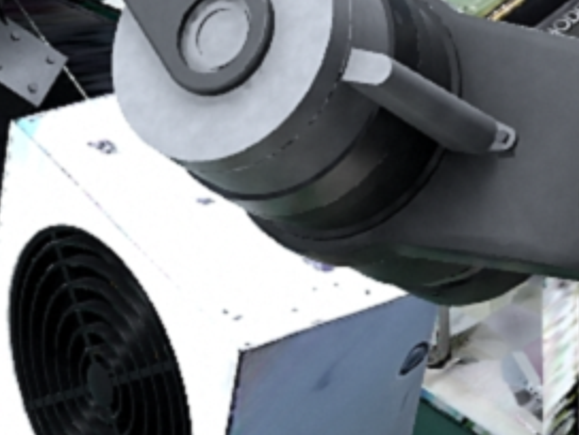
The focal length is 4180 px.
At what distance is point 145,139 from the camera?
1.162 meters

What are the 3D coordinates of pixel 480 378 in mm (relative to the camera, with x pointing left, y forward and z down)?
(-75, 1648, 63)

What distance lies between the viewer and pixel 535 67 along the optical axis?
3.864 feet

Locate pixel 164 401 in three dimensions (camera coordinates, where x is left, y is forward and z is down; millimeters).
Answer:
(42, 1396, 62)

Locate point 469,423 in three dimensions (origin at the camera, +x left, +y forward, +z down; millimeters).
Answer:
(-70, 1635, 80)

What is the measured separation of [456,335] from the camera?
166.5 cm

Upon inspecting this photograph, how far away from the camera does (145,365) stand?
1402mm

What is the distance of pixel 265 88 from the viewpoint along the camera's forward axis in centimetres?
114.4

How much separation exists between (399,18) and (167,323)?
23.7 centimetres

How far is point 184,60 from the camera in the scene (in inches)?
45.67

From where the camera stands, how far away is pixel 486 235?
1.169 m

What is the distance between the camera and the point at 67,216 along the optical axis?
4.627 ft

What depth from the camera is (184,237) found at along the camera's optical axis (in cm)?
138.6
